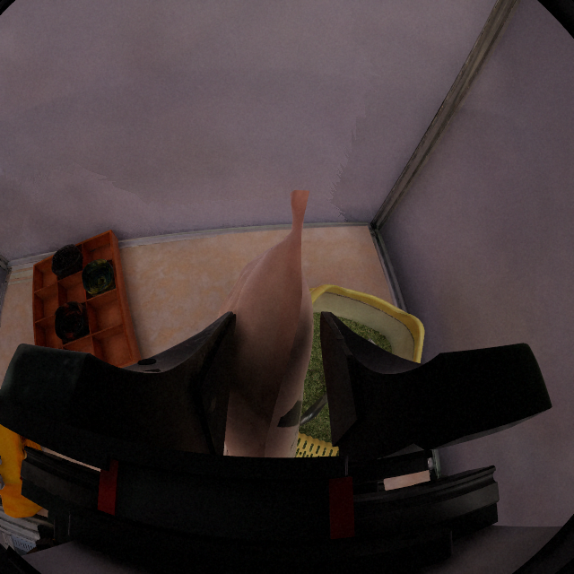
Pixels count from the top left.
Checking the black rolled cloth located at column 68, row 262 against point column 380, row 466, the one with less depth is point column 380, row 466.
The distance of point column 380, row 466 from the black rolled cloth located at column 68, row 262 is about 0.726 m.
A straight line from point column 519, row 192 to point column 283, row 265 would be 0.470 m long.
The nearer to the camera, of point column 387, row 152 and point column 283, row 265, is point column 283, row 265.
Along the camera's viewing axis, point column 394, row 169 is 0.590 m out.
